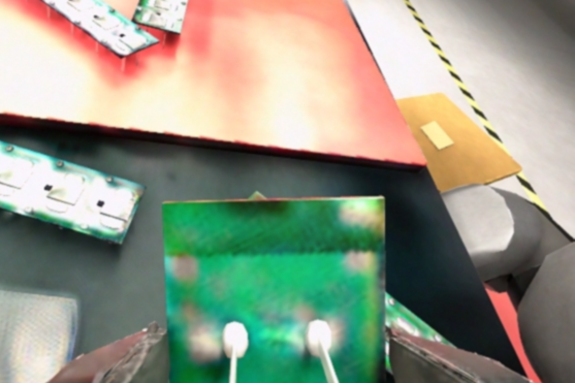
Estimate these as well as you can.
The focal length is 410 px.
> Calculate the end-effector-frame translation, excluding approach, that aligns the gripper with the board located at (168, 7). Report lengths in centimeters. Roughly is fine. Spell it out.
seven centimetres to the left; eleven centimetres up
> What advance is still needed to bring the fingertips level with the board located at (168, 7)? Report lengths in centimeters. Roughly is fine. Spell it out.
thirty-one centimetres
